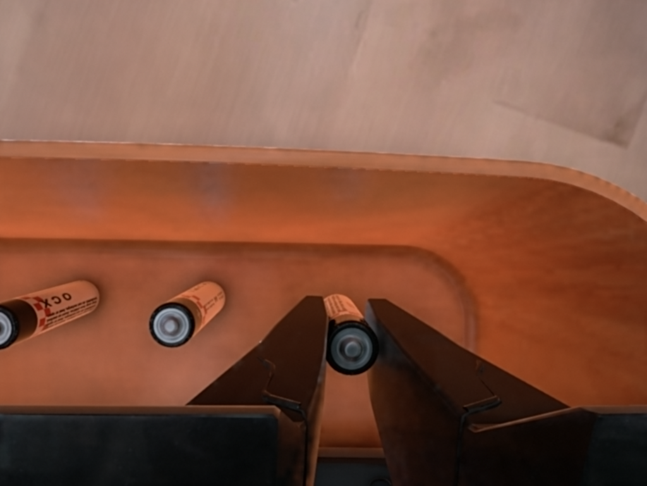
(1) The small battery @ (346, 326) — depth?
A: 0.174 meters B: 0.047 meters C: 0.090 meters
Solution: C
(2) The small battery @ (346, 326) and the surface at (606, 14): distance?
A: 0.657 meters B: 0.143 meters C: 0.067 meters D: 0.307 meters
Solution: B
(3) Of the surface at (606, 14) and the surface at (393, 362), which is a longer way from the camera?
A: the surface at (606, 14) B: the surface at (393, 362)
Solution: A
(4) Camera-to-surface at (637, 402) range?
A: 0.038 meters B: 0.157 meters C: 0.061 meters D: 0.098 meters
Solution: D
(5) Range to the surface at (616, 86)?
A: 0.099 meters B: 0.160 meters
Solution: B
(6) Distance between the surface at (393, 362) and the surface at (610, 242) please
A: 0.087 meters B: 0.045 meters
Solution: B
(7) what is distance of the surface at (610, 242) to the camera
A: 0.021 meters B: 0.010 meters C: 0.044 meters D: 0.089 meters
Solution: D
